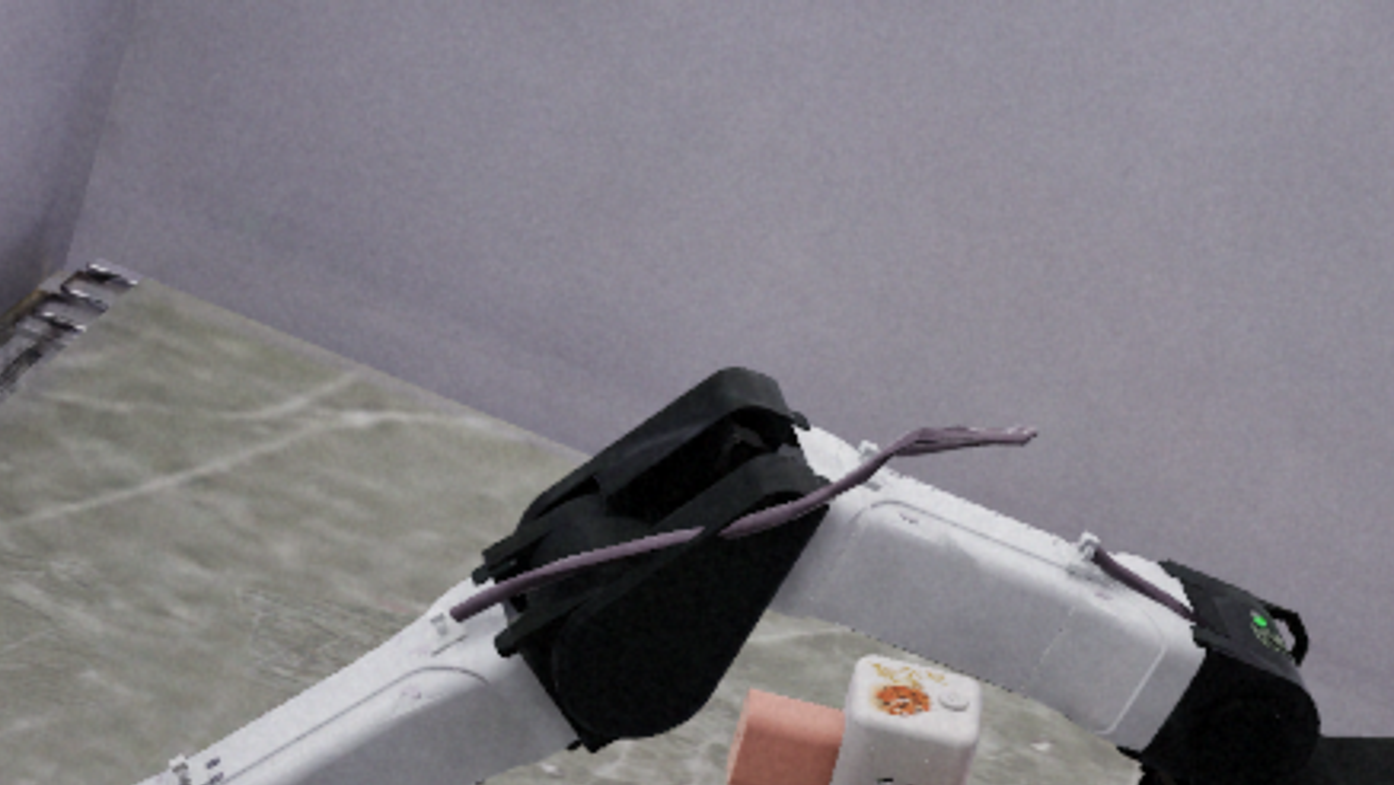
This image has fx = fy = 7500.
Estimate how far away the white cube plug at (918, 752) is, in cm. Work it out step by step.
True size ≈ 5.8 cm
Endpoints: (842, 735), (972, 765)
Size in the image = √((972 - 842)² + (765 - 735)²) = 133 px
Distance from the camera = focal length × true size / size in the image = 7500 × 5.8 / 133 = 327.1 cm
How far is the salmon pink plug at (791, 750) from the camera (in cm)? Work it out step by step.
True size ≈ 4.6 cm
Endpoints: (734, 736), (835, 761)
Size in the image = √((835 - 734)² + (761 - 736)²) = 104 px
Distance from the camera = focal length × true size / size in the image = 7500 × 4.6 / 104 = 331.7 cm
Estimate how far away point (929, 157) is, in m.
3.480
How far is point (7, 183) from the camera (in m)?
3.531
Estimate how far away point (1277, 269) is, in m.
3.440
